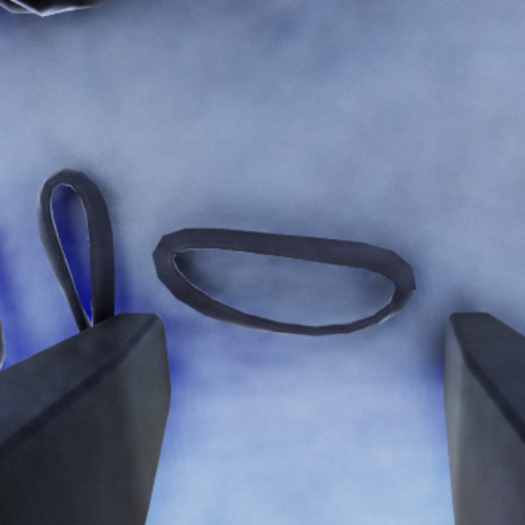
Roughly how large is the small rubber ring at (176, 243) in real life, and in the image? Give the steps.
Actual span ~ 2.5 cm
Opposite edges: (156, 272), (413, 296)
Span in pixels = sqrt((413 - 156)**2 + (296 - 272)**2) = 258 px
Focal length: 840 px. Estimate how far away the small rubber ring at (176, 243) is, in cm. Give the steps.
Depth = focal length * actual span / span in pixels = 840 * 2.5 / 258 = 8.1 cm
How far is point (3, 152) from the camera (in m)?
0.079
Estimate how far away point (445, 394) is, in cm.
8.5
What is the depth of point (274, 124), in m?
0.078
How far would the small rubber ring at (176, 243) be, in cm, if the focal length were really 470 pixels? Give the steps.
Depth = focal length * actual span / span in pixels = 470 * 2.5 / 258 = 4.6 cm
